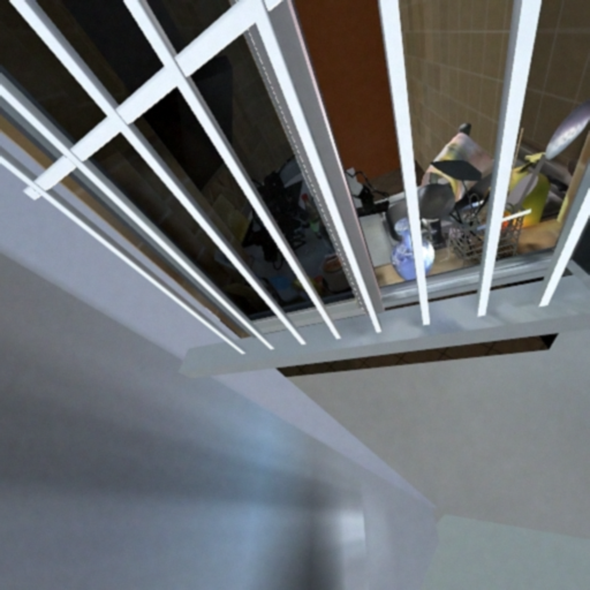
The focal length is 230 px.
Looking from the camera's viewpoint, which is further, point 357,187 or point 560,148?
point 357,187

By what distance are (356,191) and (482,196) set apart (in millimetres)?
596

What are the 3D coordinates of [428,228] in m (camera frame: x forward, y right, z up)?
(0.896, 0.515, 0.257)

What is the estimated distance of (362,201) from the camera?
121.5 centimetres

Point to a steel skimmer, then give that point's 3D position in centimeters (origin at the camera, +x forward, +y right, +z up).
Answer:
(574, 128), at (45.4, 54.8, 32.6)

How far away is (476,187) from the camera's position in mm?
1091

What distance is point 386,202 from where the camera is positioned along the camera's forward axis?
3.990ft

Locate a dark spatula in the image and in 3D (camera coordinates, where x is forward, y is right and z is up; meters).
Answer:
[461, 173], at (0.544, 0.391, 0.286)

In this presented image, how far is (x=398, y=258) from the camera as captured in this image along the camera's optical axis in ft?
2.291

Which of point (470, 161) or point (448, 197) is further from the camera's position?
point (470, 161)

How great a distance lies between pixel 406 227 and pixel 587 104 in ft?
1.197

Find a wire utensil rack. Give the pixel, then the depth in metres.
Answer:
(475, 227), 0.608 metres

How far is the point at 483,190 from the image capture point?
3.580 ft

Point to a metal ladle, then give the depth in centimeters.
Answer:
[441, 198], 52.8 centimeters

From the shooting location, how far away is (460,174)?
1.809ft

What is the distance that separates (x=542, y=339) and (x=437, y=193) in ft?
4.238

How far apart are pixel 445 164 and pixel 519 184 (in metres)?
0.229

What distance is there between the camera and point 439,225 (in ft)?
2.838

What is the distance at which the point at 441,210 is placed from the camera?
54.4cm

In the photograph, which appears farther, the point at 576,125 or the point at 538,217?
the point at 538,217

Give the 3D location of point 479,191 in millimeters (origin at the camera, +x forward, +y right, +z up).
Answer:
(1099, 878, 490)
